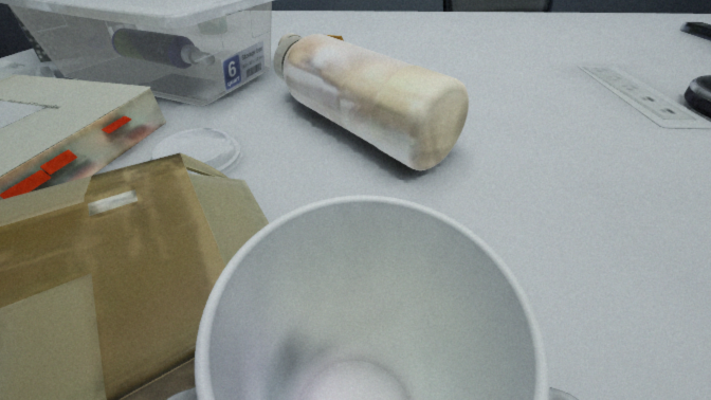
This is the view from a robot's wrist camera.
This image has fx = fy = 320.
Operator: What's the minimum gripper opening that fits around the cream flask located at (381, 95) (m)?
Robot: 0.085
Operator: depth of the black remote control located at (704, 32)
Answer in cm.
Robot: 72.6
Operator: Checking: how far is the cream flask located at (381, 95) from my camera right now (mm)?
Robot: 288
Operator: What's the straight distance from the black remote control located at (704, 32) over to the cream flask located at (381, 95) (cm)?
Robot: 90.4
